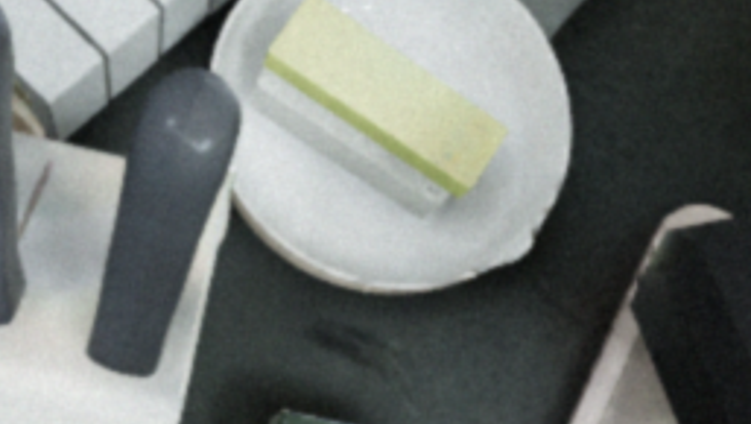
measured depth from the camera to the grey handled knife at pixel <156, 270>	6 inches
